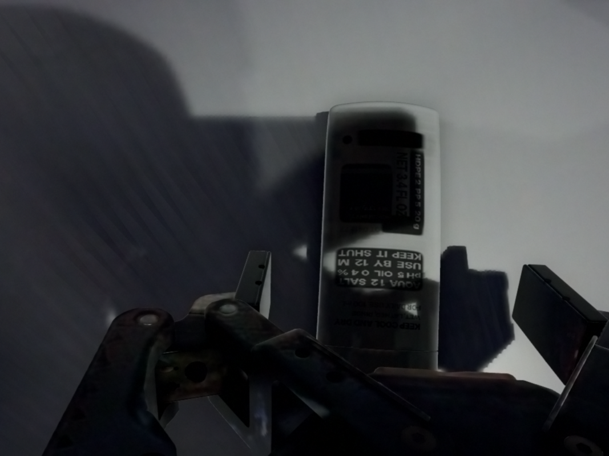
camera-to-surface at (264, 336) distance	0.104 meters.
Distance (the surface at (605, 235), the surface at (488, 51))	0.097 meters.
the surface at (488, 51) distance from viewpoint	0.217 meters.
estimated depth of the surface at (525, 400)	0.092 meters.
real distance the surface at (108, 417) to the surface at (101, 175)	0.154 meters.
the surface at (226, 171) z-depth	0.209 meters.
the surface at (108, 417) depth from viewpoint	0.079 meters.
